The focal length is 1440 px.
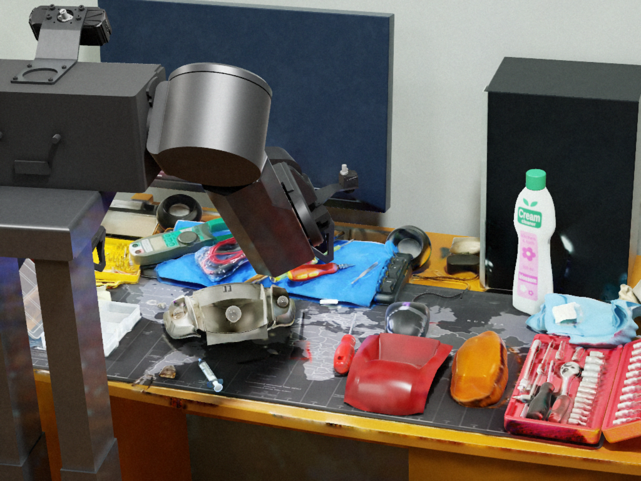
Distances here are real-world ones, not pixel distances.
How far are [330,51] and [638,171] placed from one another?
0.53m

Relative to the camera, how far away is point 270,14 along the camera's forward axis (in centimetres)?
236.1

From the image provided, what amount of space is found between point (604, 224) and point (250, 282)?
22.47 inches

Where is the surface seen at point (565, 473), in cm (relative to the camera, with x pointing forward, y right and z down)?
(197.8, 33.7, 32.0)

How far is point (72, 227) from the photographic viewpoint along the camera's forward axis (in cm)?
156.1

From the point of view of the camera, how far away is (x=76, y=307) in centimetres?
161.3

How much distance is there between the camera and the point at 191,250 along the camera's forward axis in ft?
7.94

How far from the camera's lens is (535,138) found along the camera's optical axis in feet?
7.25

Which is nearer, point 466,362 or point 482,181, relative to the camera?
point 466,362

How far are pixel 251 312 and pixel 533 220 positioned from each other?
0.45 meters

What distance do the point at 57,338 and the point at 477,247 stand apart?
3.173ft

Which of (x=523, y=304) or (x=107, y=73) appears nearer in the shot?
(x=107, y=73)

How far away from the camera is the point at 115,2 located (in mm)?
2447

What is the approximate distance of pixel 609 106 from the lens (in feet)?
7.07

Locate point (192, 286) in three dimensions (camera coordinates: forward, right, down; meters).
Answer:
(2.386, -0.212, 0.076)

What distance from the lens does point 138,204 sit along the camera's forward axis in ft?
8.63

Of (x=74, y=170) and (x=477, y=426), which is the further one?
(x=477, y=426)
